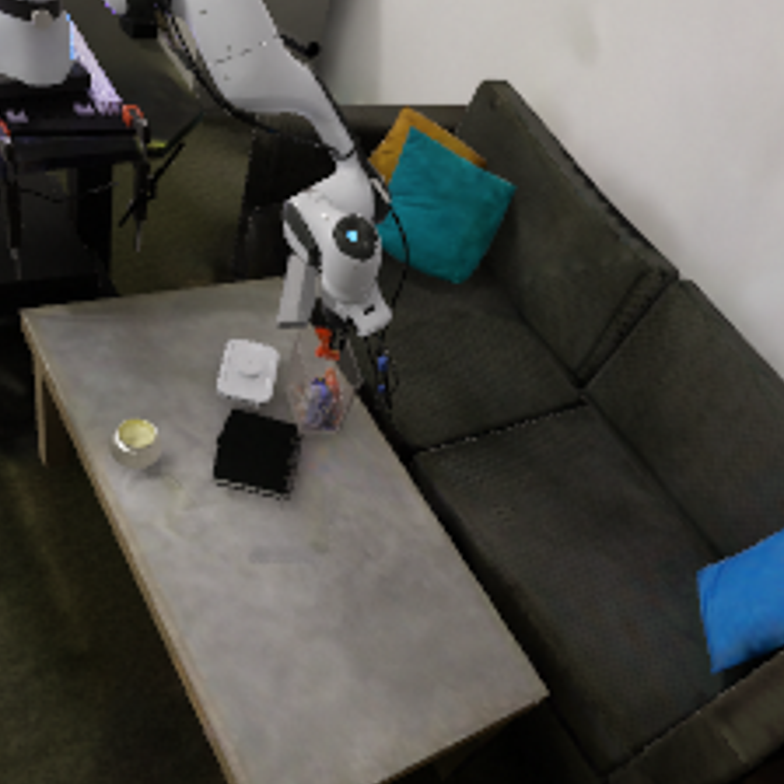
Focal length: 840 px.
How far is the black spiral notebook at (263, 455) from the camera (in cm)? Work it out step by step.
Real size ≈ 14.8 cm
Endpoints: (217, 444), (296, 463)
Size in the image = √((296 - 217)² + (463 - 444)²) = 81 px
Distance from the camera = focal length × real size / size in the image = 840 × 14.8 / 81 = 153.5 cm
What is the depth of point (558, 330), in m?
2.092
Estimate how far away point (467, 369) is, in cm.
201.6
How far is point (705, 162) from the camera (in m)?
1.963
